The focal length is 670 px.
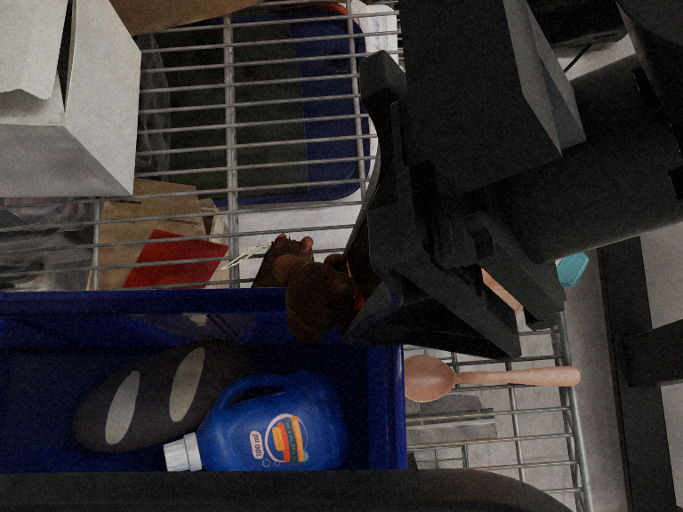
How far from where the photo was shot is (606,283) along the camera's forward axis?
1.19 metres

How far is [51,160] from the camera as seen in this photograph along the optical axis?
19.69 inches

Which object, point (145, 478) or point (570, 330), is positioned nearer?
point (145, 478)

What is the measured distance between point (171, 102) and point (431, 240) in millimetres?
875

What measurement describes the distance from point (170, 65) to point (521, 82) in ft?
3.17

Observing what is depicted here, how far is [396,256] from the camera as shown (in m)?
0.20

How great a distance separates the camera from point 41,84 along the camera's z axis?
425 mm

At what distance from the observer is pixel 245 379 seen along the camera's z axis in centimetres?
47.9

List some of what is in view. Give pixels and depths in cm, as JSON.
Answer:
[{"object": "pink spoon", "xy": [433, 373], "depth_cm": 52.7}, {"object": "blue bottle", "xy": [252, 434], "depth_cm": 45.6}]

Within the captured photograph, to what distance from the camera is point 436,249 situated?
7.80 inches

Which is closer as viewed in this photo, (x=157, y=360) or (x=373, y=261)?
(x=373, y=261)

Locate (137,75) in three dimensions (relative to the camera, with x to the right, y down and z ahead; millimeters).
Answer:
(-180, -160, 595)

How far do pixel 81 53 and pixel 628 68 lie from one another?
0.39 meters

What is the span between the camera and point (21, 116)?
1.457 ft

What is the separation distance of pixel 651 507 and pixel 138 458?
919 millimetres

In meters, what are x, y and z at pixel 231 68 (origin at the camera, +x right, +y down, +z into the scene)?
(-0.101, -0.171, 0.617)

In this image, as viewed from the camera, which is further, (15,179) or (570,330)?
(570,330)

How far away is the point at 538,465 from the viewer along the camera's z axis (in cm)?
51.2
